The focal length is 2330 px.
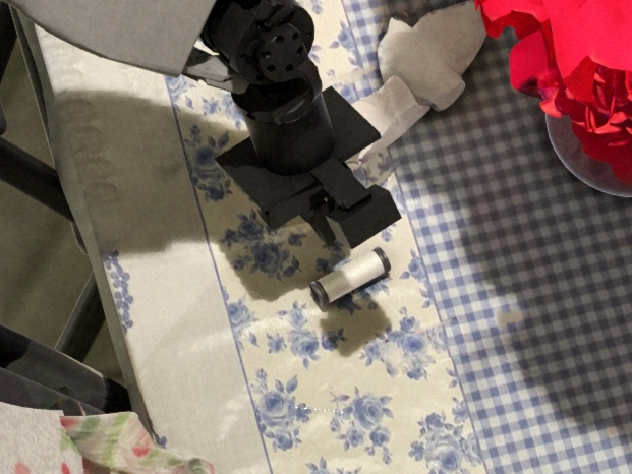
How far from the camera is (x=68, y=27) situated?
1492 millimetres

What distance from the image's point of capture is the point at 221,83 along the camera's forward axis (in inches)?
61.55

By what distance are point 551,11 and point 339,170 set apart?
0.258 m

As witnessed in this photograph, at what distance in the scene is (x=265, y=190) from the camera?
1.631m

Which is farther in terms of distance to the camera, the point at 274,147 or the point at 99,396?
the point at 99,396

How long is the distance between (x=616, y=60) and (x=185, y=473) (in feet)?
1.564

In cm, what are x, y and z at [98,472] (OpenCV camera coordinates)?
(-15.7, 17.0, 168.0)

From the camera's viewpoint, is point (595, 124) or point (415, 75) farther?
point (415, 75)

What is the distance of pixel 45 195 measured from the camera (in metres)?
1.981

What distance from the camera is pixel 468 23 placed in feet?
5.916

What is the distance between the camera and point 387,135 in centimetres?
172.8

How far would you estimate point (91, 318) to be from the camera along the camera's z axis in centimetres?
226.1

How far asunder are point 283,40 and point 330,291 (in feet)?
0.839

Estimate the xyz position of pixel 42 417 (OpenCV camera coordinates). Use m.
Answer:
(-0.197, 0.130, 1.676)

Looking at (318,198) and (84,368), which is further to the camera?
(84,368)

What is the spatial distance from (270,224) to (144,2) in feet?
0.711

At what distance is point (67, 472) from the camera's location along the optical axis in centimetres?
167.1
